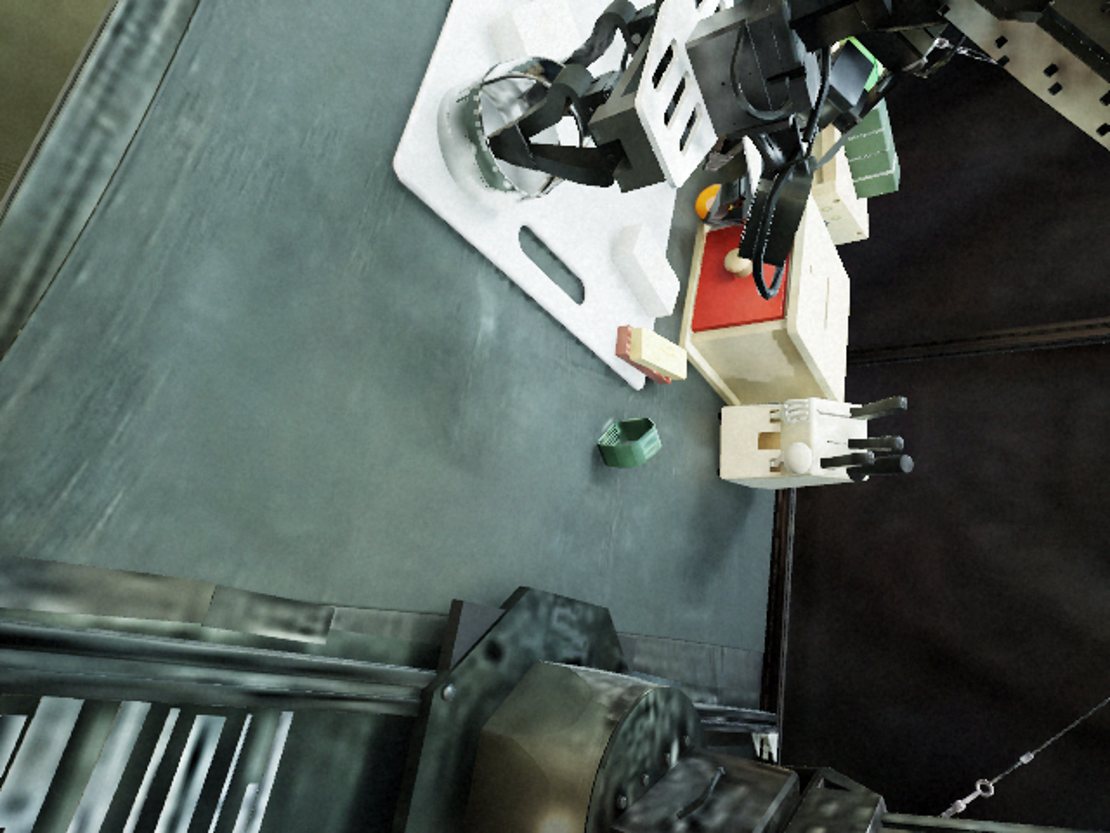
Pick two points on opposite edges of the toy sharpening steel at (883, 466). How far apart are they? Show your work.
Physical span ≈ 5.8 cm
Edges: (846, 473), (912, 461)
Apparent span = √((912 − 846)² + (473 − 461)²) = 67 px
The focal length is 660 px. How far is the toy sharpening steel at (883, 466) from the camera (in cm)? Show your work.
Depth = focal length × physical span ÷ apparent span = 660 × 5.8 ÷ 67 = 57.1 cm
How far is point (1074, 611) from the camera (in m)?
0.613
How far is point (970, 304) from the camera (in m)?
0.767
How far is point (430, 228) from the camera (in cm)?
37.1
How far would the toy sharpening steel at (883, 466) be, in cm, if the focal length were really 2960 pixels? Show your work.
Depth = focal length × physical span ÷ apparent span = 2960 × 5.8 ÷ 67 = 256.2 cm
